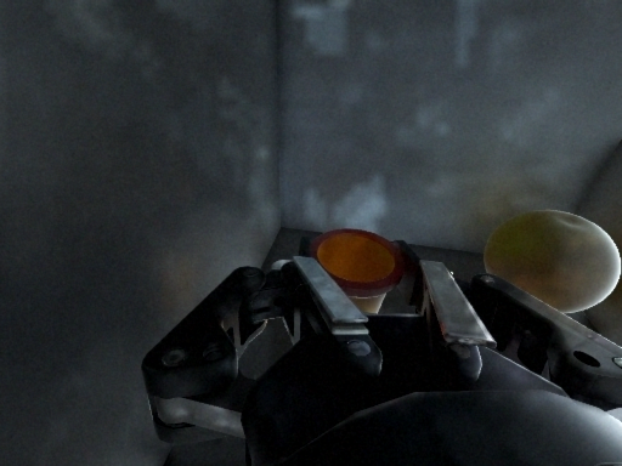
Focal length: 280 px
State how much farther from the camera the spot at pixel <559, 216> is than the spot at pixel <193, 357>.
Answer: ~10.8 centimetres
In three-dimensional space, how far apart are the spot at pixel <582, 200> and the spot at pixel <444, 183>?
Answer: ~10.2 centimetres
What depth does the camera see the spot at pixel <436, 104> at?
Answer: ~19.8 centimetres
